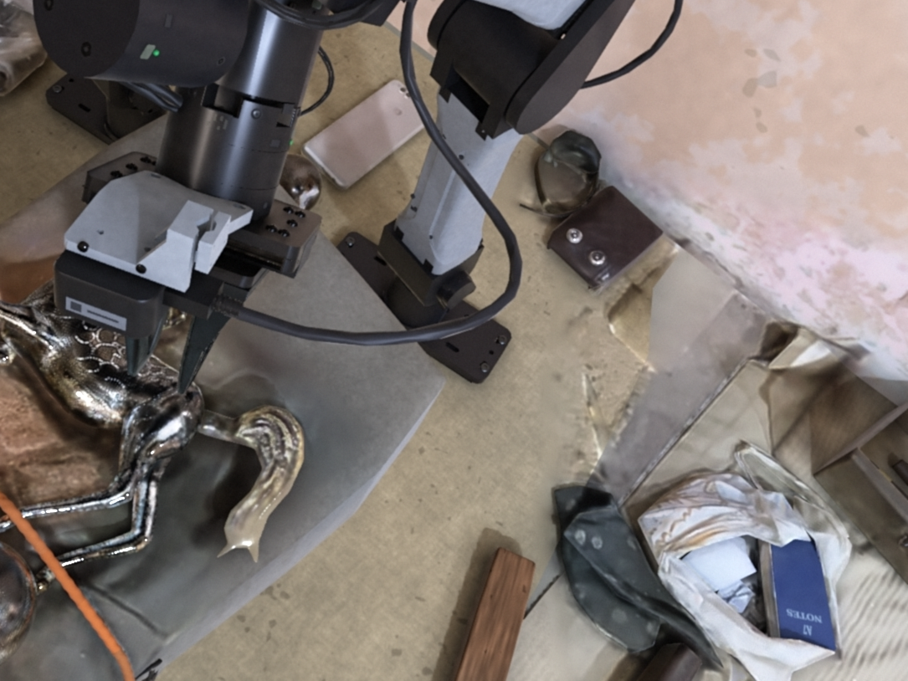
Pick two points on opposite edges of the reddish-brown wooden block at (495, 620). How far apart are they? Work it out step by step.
Physical span ≈ 4.4 cm
Opposite edges: (470, 612), (520, 628)
Apparent span = √((520 − 470)² + (628 − 612)²) = 52 px
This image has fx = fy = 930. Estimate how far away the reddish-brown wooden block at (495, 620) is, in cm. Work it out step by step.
Depth = focal length × physical span ÷ apparent span = 930 × 4.4 ÷ 52 = 78.7 cm
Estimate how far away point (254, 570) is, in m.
0.556
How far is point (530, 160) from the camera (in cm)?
109.6
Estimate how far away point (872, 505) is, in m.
0.905
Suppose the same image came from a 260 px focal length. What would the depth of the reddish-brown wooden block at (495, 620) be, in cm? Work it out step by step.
Depth = focal length × physical span ÷ apparent span = 260 × 4.4 ÷ 52 = 22.0 cm
